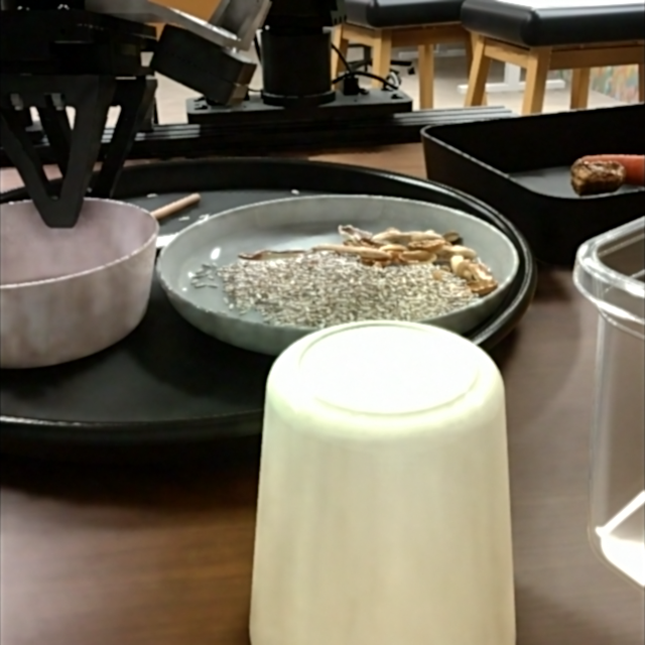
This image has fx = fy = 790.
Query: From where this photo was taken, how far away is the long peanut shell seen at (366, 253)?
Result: 43.9cm
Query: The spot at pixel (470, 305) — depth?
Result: 34.6cm
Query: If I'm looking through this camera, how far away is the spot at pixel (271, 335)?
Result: 33.5cm
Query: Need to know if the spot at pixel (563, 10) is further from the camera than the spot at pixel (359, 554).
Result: yep
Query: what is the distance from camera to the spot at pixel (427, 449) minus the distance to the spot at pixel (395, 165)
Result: -48.5cm
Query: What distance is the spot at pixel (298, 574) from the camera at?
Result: 18.8cm
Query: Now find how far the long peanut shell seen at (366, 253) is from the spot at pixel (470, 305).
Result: 10.6cm
